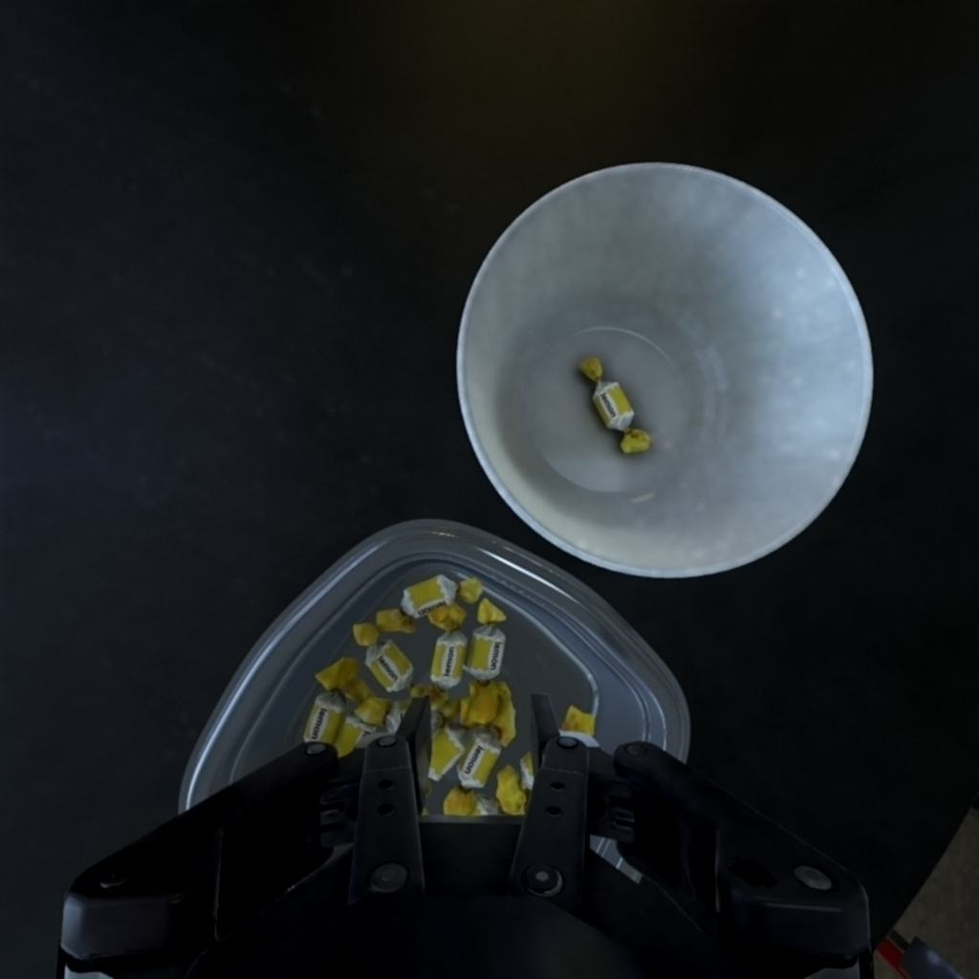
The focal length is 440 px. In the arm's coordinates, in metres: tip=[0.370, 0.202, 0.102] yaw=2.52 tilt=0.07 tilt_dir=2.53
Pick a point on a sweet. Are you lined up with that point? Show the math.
Sweet: at (385, 651)
Going straight down, the gripper lands at: (476, 682)
Gap right in the image ~ -0.043 m
Gap up in the image ~ 0.016 m
Image right, in the arm's axes = (cos(yaw), sin(yaw)) = (cos(2.52), sin(2.52)) = (-0.813, 0.582)
Image up, in the arm's axes = (-sin(yaw), cos(yaw)) = (-0.582, -0.813)
Move = gap right * image right + gap up * image up = -0.043 * (-0.813, 0.582) + 0.016 * (-0.582, -0.813) = (0.026, -0.038) m
New position = tip + move = (0.370, 0.202) + (0.026, -0.038) = (0.396, 0.164) m
Length of the move = sqrt(0.026**2 + (-0.038)**2) = 0.046 m
Lined up (within 0.02 m)? 0.046 >= 0.02, so no
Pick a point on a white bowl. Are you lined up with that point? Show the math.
White bowl: at (662, 320)
Going straight down, the gripper lands at: (476, 682)
Gap right in the image ~ 0.099 m
Gap up in the image ~ 0.185 m
Image right, in the arm's axes = (cos(yaw), sin(yaw)) = (cos(2.52), sin(2.52)) = (-0.813, 0.582)
Image up, in the arm's axes = (-sin(yaw), cos(yaw)) = (-0.582, -0.813)
Move = gap right * image right + gap up * image up = 0.099 * (-0.813, 0.582) + 0.185 * (-0.582, -0.813) = (-0.188, -0.093) m
New position = tip + move = (0.370, 0.202) + (-0.188, -0.093) = (0.182, 0.109) m
Length of the move = sqrt((-0.188)**2 + (-0.093)**2) = 0.210 m
Lined up (within 0.02 m)? 0.210 >= 0.02, so no
